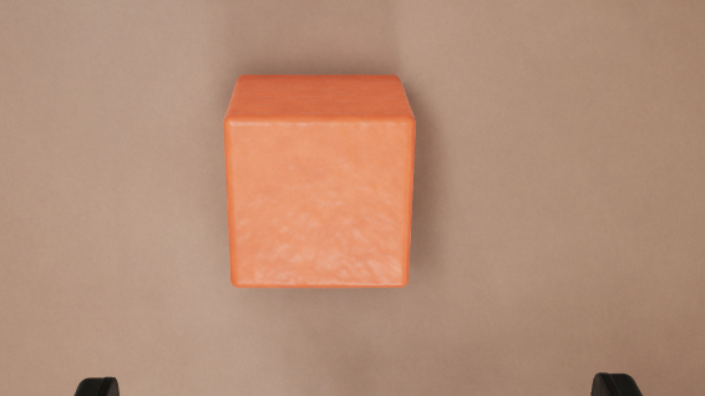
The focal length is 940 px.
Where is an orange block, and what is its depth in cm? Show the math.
Pixel: (297, 222)
Edges: (225, 181), (413, 181)
Span in the image = 413 - 225 = 188 px
Actual span ≈ 5.1 cm
Distance from the camera = focal length × actual span / span in the image = 940 × 5.1 / 188 = 25.5 cm
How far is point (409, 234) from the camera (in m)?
0.262
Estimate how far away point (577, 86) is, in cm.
29.5
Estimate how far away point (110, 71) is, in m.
0.292
